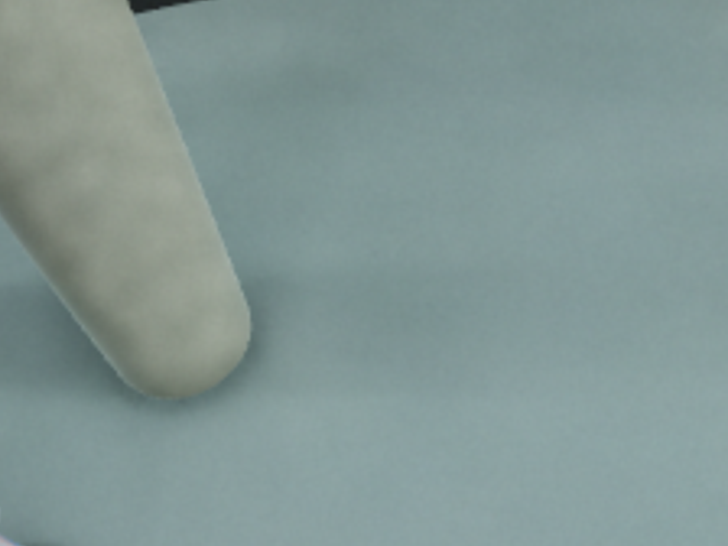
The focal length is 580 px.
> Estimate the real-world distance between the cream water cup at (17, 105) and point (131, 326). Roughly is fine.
Approx. 9 cm.
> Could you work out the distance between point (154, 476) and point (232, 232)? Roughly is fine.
Approx. 13 cm.
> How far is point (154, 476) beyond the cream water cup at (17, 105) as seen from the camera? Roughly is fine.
Approx. 9 cm.
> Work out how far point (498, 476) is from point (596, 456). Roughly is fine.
Approx. 4 cm.
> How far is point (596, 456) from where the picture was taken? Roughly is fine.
Approx. 20 cm.
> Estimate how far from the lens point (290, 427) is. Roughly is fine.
Approx. 22 cm.
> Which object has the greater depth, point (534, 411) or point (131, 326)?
Point (534, 411).
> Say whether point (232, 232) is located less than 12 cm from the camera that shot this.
No.
